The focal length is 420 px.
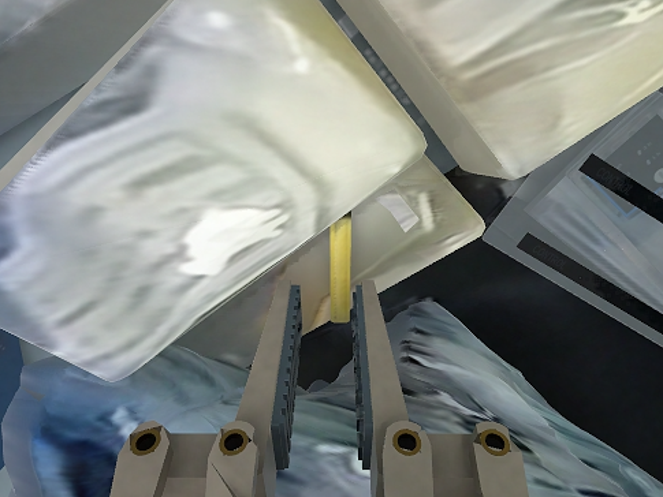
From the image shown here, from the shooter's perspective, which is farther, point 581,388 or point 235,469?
point 581,388

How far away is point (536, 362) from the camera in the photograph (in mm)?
282

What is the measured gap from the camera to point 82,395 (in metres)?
0.163

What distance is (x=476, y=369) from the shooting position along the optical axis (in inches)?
8.60

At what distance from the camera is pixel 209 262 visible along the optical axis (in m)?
0.137

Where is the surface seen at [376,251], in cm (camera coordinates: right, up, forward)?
(2.3, -0.2, 20.9)

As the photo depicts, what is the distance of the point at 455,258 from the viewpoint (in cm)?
26.1

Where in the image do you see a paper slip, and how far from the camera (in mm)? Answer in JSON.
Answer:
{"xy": [394, 200], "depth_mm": 199}

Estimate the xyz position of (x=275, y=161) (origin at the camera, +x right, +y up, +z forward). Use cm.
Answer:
(-1.7, 2.7, 12.9)

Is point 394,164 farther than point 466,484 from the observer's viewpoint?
Yes

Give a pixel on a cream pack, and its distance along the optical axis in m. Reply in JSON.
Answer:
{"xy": [205, 85], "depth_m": 0.129}

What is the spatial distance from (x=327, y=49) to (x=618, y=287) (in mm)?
217

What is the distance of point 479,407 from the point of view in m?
0.191

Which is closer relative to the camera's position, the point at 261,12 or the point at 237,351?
the point at 261,12

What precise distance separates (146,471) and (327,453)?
0.095 meters

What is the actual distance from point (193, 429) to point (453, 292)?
172 mm

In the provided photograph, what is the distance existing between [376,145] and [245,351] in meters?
0.148

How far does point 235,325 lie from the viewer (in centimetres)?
22.7

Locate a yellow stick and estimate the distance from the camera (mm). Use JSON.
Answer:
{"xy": [341, 264], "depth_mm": 205}

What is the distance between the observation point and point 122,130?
0.133 metres
